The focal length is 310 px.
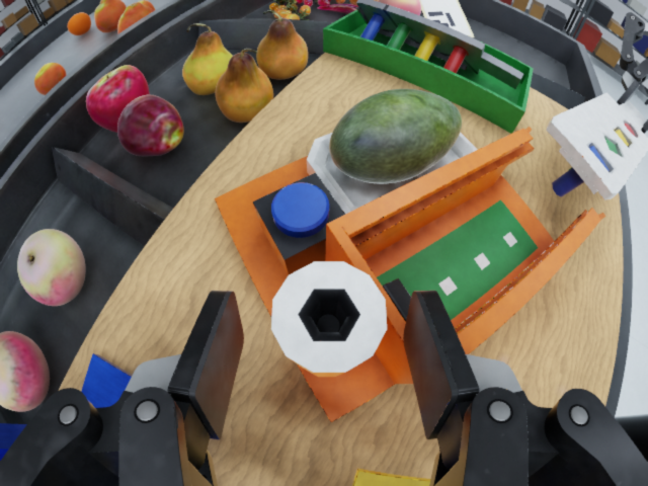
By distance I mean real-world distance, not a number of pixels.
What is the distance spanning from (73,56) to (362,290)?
0.96m

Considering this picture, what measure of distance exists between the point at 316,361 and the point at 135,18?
0.71 metres

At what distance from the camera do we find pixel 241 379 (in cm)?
15.8

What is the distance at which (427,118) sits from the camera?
16.3 cm

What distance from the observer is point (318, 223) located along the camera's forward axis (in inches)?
6.05

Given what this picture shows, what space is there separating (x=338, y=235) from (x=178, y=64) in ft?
1.69

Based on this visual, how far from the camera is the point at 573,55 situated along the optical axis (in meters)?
0.45

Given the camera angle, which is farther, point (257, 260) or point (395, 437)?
point (257, 260)

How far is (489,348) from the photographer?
0.539 ft

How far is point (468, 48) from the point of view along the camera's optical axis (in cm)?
23.3

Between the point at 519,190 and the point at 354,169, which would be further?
the point at 519,190

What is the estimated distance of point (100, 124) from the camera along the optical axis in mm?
327

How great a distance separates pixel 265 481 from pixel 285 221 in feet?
0.47

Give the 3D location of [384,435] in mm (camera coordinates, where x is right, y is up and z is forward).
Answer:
(33, -105, 145)

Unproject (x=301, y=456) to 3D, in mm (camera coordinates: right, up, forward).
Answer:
(-12, -115, 140)

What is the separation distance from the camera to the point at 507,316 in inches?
4.38

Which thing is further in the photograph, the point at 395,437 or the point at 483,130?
the point at 483,130

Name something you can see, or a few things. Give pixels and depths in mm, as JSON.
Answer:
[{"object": "white cover", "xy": [577, 125], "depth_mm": 149}, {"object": "divider", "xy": [110, 188], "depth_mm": 270}, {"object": "orange", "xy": [80, 27], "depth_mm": 561}, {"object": "green fruit", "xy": [429, 127], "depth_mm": 164}, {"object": "pink yellow apple", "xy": [57, 256], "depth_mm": 219}]
